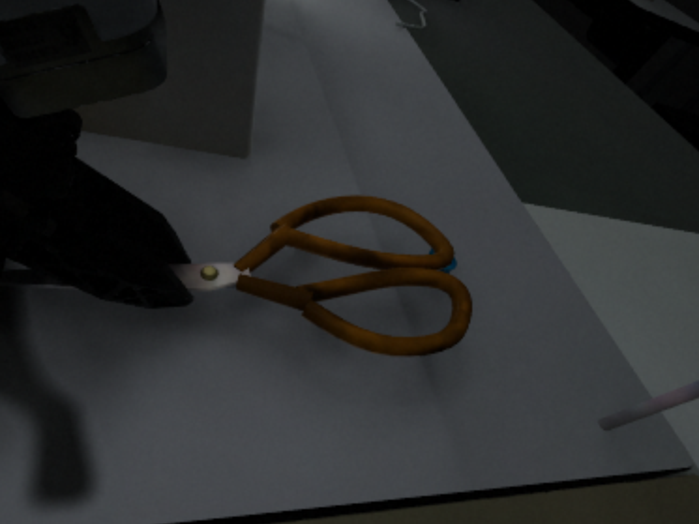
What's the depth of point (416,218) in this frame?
~26.6 centimeters
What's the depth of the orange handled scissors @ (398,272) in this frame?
~22.7 centimeters
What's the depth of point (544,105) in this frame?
~70.6 centimeters
